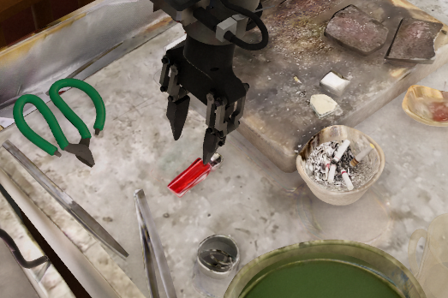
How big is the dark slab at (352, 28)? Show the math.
True span: about 7.5 cm
Opposite edges: (332, 16), (381, 47)
Span in the image = sqrt((381 - 332)^2 + (47 - 16)^2) = 58 px
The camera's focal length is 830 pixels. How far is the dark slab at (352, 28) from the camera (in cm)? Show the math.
Depth = focal length * true span / span in the image = 830 * 7.5 / 58 = 107.3 cm
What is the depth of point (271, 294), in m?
0.776
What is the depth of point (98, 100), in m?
1.002
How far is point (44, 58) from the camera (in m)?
1.338
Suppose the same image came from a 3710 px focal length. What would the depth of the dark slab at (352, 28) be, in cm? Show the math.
Depth = focal length * true span / span in the image = 3710 * 7.5 / 58 = 479.7 cm
